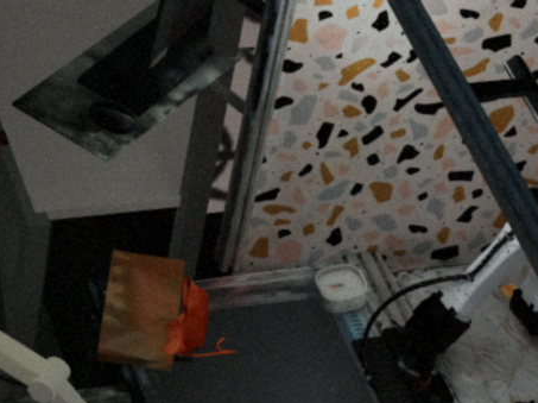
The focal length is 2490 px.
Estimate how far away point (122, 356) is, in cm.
439.6
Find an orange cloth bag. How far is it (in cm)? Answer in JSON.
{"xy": [194, 298], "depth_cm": 454.8}
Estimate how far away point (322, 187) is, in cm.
457.7
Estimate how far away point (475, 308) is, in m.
4.418
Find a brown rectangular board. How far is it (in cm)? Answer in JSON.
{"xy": [127, 310], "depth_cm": 447.9}
